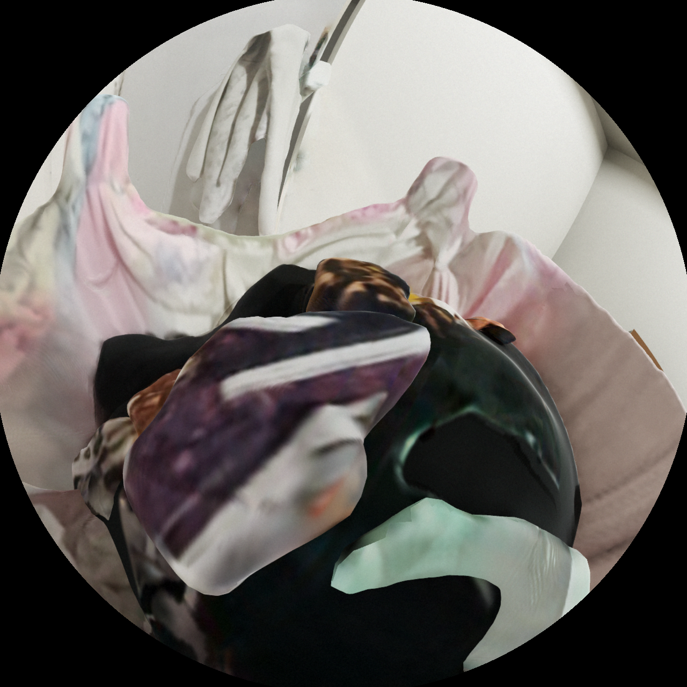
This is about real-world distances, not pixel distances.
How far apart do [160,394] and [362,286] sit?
0.194 metres

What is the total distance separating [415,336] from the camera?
0.136 meters

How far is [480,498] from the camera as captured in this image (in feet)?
0.312

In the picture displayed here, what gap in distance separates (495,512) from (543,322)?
0.321 meters

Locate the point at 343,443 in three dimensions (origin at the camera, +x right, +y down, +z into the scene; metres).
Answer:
(0.000, 0.038, 0.087)

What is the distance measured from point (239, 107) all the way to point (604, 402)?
0.844m

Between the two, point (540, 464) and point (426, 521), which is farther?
point (540, 464)

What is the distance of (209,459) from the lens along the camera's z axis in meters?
0.080

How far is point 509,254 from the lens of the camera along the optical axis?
0.968ft

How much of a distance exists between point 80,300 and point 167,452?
285 mm

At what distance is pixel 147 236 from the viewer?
213 mm

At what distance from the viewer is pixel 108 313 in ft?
0.738

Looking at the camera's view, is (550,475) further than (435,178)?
No

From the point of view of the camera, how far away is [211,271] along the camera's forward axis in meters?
0.308

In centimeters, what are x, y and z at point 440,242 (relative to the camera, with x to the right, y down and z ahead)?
(13.7, -14.3, 30.3)

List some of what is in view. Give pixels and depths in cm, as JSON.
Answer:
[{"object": "small white block", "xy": [312, 80], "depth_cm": 32.0}, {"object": "purple garment", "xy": [220, 432], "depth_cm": 8.9}, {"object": "greyish white hanging towel", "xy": [253, 89], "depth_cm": 28.6}, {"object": "orange black garment", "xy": [504, 337], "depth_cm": 23.8}, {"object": "mint green garment", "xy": [489, 556], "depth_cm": 5.4}]

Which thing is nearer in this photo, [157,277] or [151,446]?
[151,446]

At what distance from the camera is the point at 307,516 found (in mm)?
69
